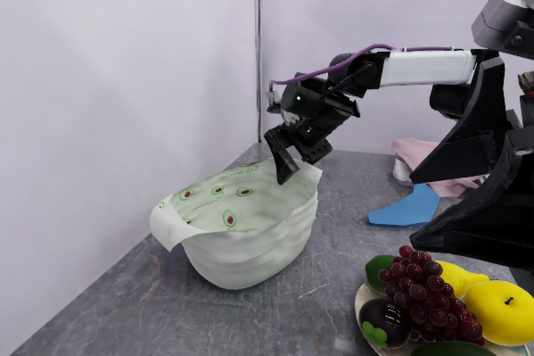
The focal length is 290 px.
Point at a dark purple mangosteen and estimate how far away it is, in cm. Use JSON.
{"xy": [385, 316], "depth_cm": 37.3}
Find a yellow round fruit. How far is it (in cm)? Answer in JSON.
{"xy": [518, 323], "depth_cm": 35.4}
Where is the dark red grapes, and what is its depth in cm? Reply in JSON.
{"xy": [440, 319], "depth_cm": 35.4}
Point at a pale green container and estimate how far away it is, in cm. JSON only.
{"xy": [240, 212], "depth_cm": 71.8}
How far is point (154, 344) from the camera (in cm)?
43.3
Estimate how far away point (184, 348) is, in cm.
42.5
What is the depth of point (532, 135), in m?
0.154
